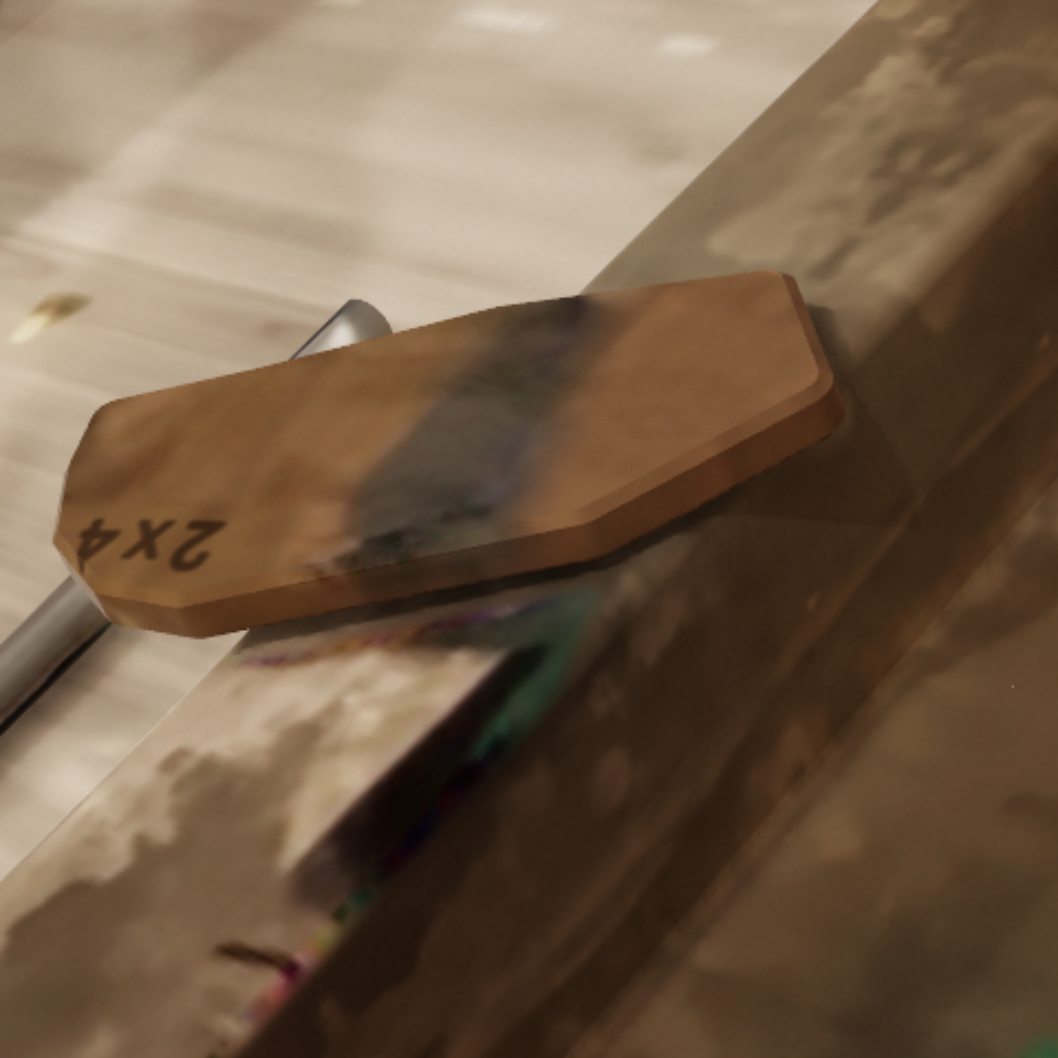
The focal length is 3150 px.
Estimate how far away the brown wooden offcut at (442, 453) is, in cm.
75.7
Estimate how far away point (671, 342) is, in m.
0.72
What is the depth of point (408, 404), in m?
0.74
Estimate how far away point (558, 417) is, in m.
0.71
